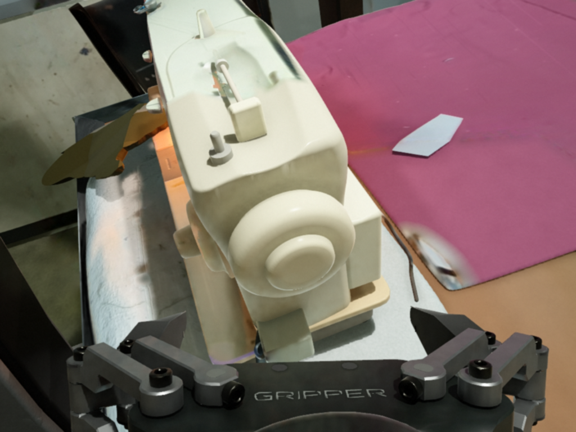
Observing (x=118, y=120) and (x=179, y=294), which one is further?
(x=118, y=120)

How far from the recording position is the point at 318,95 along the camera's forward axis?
0.321 metres

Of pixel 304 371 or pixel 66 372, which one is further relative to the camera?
pixel 66 372

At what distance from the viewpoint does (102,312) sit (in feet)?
1.760

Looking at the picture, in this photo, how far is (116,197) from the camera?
65.5 cm

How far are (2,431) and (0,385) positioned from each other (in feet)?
0.403

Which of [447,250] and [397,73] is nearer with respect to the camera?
[447,250]

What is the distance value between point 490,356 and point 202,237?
25.9cm

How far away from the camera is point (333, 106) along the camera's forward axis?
30.60 inches

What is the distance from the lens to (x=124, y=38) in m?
0.989

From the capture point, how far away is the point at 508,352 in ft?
0.420

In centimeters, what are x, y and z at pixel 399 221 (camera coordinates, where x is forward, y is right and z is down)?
(59.5, 14.0, 0.7)

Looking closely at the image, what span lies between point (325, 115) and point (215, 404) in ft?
0.731

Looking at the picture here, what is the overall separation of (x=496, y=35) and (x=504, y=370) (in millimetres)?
868

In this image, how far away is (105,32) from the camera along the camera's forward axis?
3.119 feet

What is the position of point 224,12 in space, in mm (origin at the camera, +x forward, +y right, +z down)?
(405, -55, -174)

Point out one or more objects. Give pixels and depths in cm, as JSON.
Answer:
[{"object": "dark cord", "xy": [410, 262], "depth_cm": 51.9}]

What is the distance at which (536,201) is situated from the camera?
1.915 ft
